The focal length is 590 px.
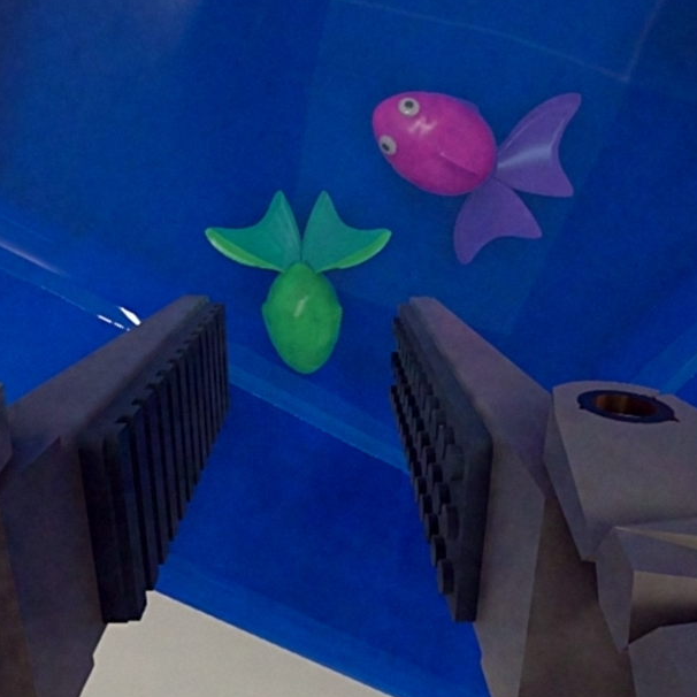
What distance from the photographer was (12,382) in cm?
10.9

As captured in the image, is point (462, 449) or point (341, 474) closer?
point (462, 449)

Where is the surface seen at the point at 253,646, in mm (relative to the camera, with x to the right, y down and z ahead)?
(-41, 128, 250)

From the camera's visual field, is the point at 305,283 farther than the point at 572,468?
Yes

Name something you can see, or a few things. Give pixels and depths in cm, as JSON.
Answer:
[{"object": "pink toy fish", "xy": [410, 130], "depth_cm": 10.5}, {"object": "green toy fish", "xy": [288, 312], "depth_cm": 12.4}]

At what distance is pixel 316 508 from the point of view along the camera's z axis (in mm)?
123

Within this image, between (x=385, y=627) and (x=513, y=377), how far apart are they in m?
0.071

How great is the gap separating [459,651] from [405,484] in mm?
40

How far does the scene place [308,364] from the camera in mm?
131

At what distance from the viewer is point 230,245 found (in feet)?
0.409

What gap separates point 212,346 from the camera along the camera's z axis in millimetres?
90

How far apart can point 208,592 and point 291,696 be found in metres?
0.201

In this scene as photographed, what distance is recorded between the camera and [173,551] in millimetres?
102

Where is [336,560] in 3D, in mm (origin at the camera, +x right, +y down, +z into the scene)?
(-2, 42, 115)

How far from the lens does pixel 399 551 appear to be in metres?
0.126

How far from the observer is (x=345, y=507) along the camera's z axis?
0.416 ft

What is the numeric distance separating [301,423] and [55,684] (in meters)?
0.098

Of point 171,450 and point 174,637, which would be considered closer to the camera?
point 171,450
